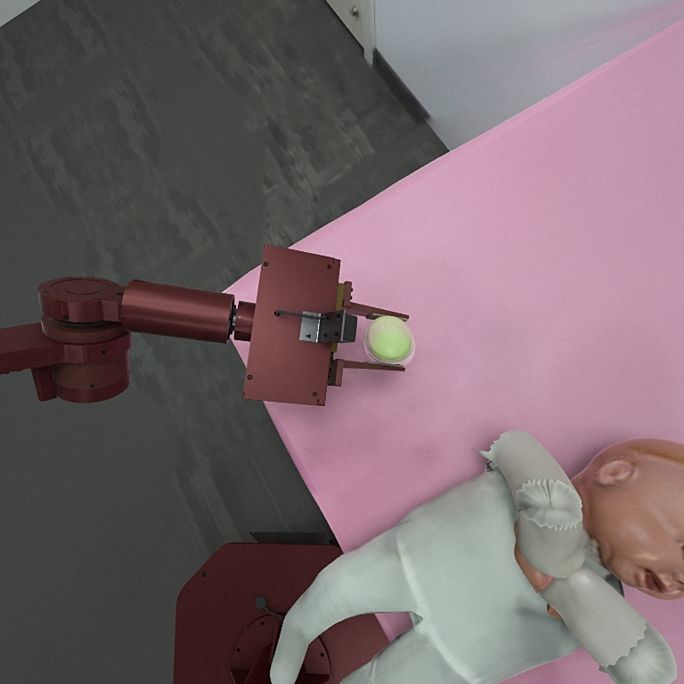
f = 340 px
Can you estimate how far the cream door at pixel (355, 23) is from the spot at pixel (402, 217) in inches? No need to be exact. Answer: 53 inches.
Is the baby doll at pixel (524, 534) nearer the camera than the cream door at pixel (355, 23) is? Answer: Yep.
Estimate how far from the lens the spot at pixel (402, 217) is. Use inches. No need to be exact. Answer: 18 inches.
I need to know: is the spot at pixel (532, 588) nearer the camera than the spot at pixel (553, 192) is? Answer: Yep.
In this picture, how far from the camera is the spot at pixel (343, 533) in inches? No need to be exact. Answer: 16 inches.
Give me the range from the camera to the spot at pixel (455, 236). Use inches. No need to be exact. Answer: 17 inches.
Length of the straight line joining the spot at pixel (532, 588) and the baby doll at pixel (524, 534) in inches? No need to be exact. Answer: 2 inches.
